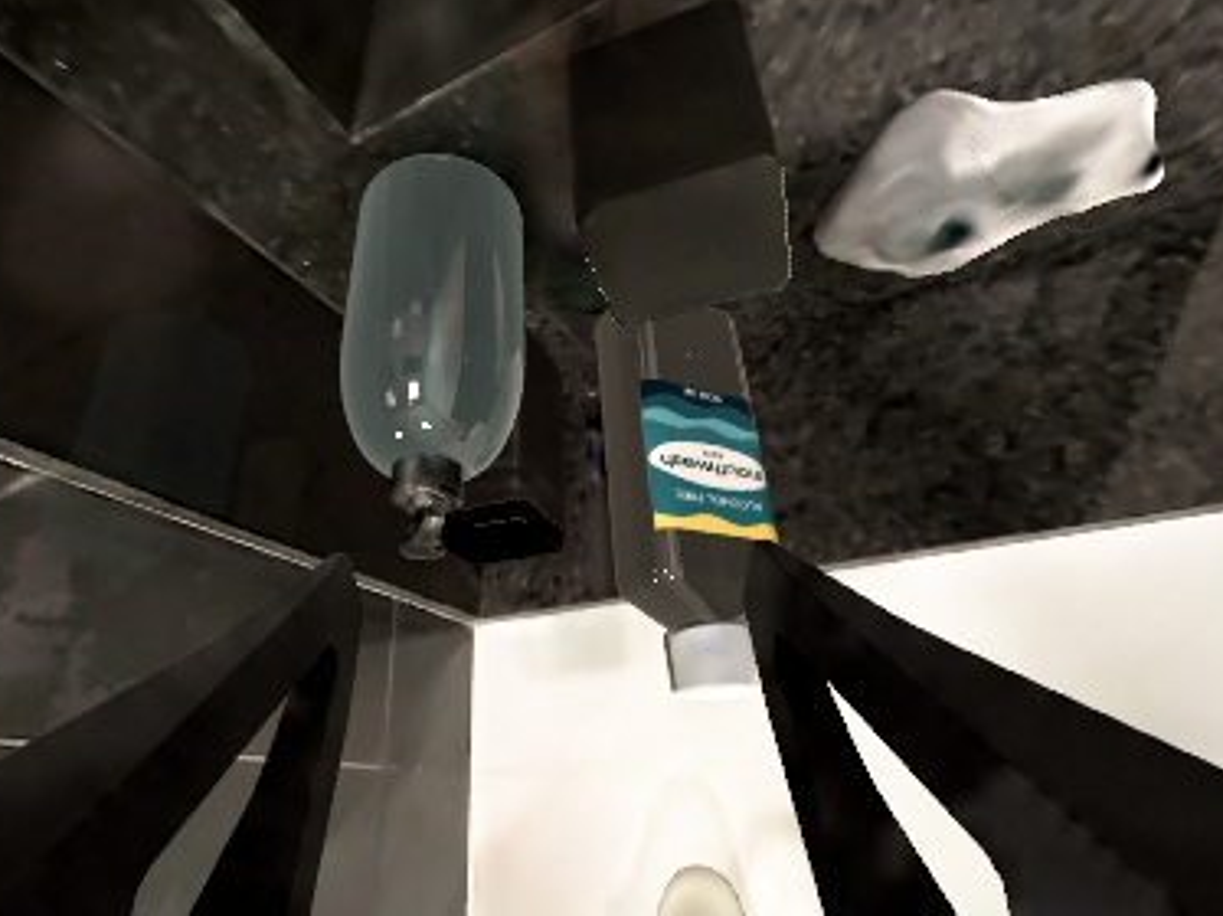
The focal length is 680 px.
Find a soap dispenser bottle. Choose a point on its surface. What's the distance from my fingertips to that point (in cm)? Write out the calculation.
Where the fingertips would meet: at (550, 576), depth ≈ 11.4 cm
Soap dispenser bottle: at (436, 243), depth ≈ 27.3 cm
Forward = object depth − fingertip depth = 27.3 − 11.4 = 15.9 cm
Right of the fingertips ≈ -4.0 cm
Down from the fingertips ≈ -10.3 cm
Distance = √(forward² + right² + down²) = √(15.9² + (-4.0)² + (-10.3)²) = 19.4 cm
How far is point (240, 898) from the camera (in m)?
0.085
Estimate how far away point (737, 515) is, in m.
0.334
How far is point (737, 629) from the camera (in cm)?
31.0
